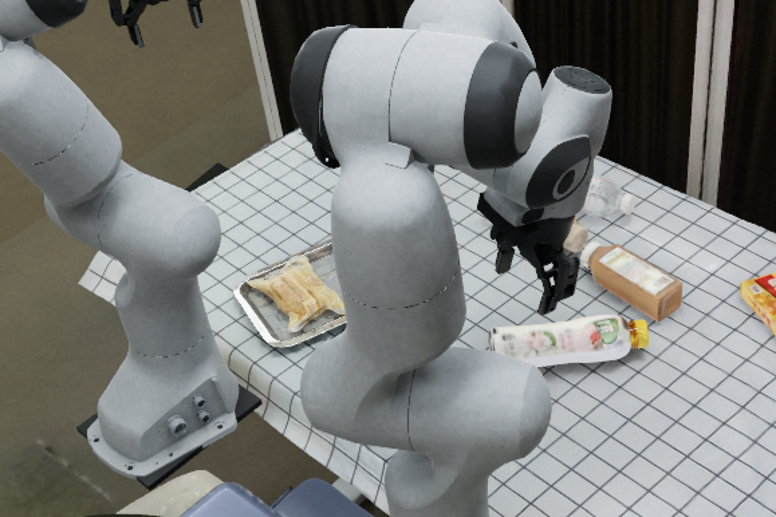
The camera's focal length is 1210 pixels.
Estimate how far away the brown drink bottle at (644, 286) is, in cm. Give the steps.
Real size ≈ 15.0 cm
Edge pixels: (591, 254), (679, 307)
Apparent size = sqrt((679 - 591)^2 + (307 - 254)^2) = 103 px
Depth = focal length * real size / apparent size = 1210 * 15.0 / 103 = 176.2 cm
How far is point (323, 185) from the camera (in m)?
2.073
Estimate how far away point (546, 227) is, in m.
1.513
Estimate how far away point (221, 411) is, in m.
1.686
